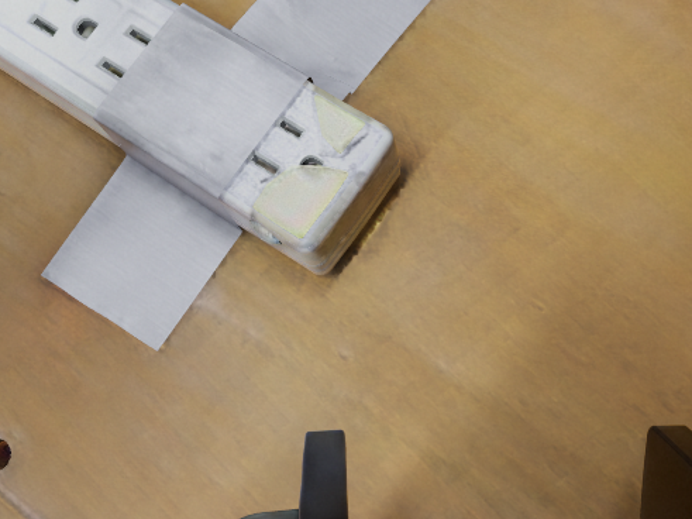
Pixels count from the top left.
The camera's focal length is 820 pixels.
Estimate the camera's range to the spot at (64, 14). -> The camera sees the spot at (64, 14) at a depth of 0.252 metres.
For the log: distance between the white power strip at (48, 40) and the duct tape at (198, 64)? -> A straight line from the white power strip at (48, 40) to the duct tape at (198, 64) would be 0.049 metres long.
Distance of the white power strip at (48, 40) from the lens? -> The image puts the white power strip at (48, 40) at a depth of 0.250 metres.
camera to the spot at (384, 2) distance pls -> The spot at (384, 2) sits 0.270 metres from the camera.
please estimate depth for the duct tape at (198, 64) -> In this image, the depth of the duct tape at (198, 64) is roughly 0.239 metres.
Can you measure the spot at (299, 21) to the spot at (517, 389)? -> From the spot at (299, 21) to the spot at (517, 389) it is 0.138 metres.
